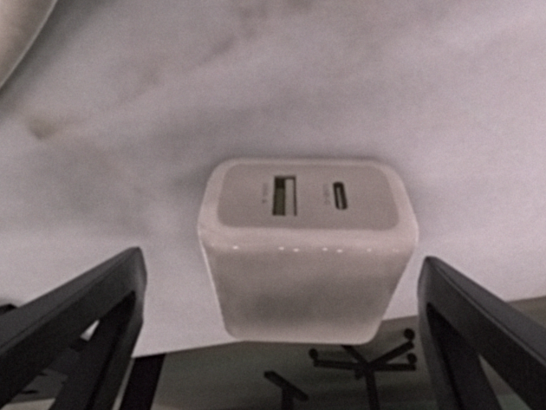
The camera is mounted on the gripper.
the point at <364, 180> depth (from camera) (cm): 8
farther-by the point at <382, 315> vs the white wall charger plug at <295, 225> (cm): 2
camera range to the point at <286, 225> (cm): 7
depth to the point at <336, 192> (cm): 8
